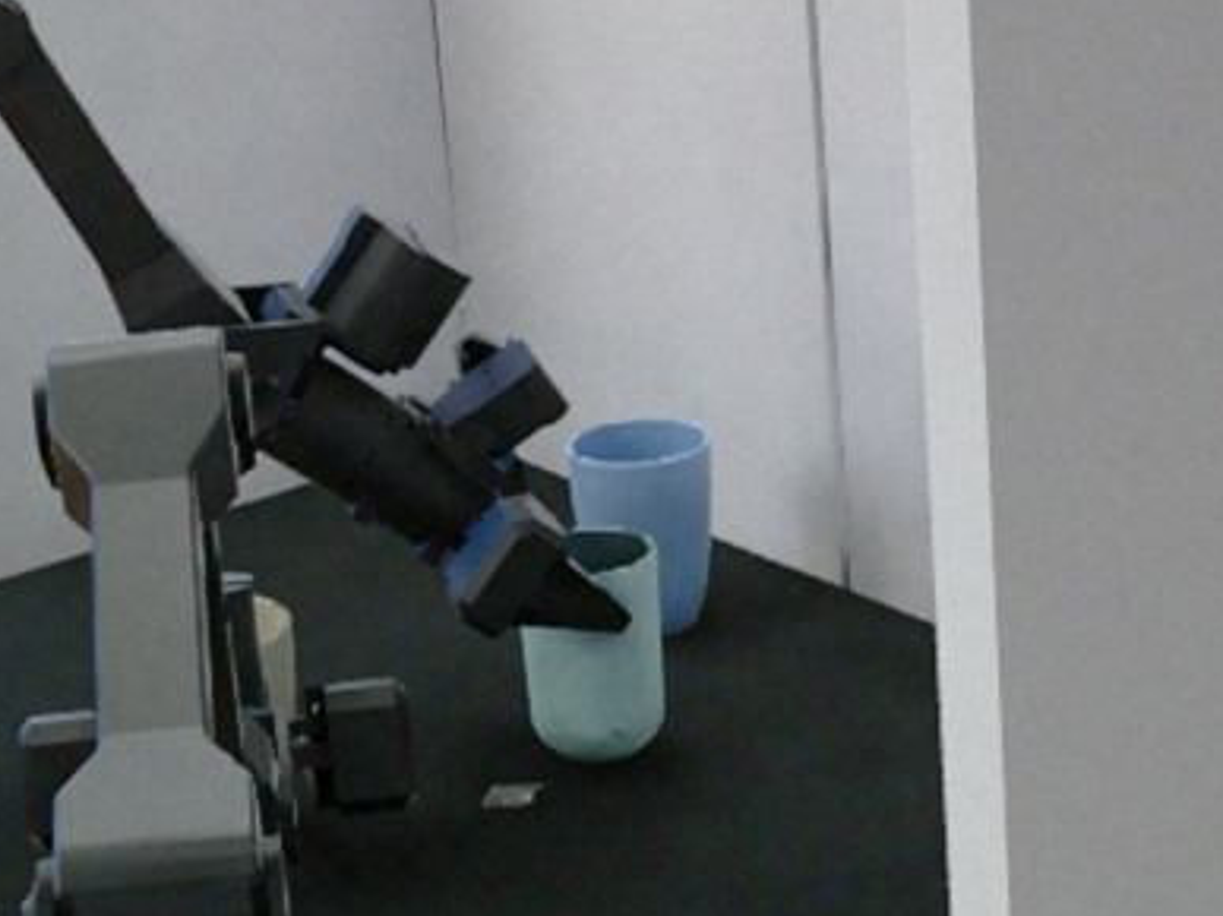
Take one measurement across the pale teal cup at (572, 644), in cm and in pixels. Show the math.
True size ~ 6.8 cm
Edge pixels: (525, 647), (660, 641)
Size in pixels = sqrt((660 - 525)**2 + (647 - 641)**2) = 135 px
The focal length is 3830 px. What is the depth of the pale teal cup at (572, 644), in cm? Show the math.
Depth = focal length * true size / size in pixels = 3830 * 6.8 / 135 = 192.9 cm
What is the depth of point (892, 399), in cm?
205.9
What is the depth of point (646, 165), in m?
2.206
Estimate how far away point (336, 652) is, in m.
2.127
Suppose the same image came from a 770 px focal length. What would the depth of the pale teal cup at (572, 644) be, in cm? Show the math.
Depth = focal length * true size / size in pixels = 770 * 6.8 / 135 = 38.8 cm
